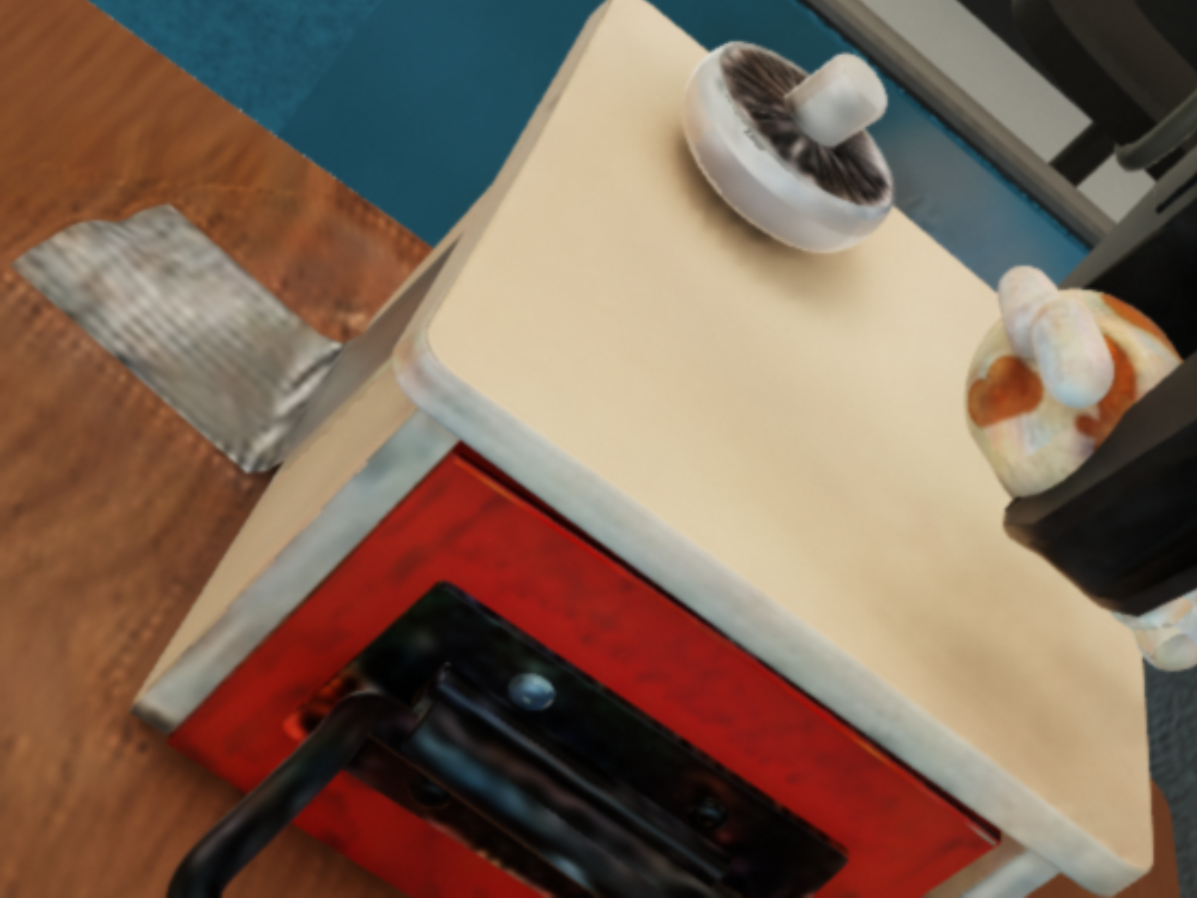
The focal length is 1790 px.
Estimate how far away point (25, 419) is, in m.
0.331
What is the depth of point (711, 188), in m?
0.345
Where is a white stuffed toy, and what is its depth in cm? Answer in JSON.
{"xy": [1060, 389], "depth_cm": 25.1}
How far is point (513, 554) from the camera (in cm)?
27.8
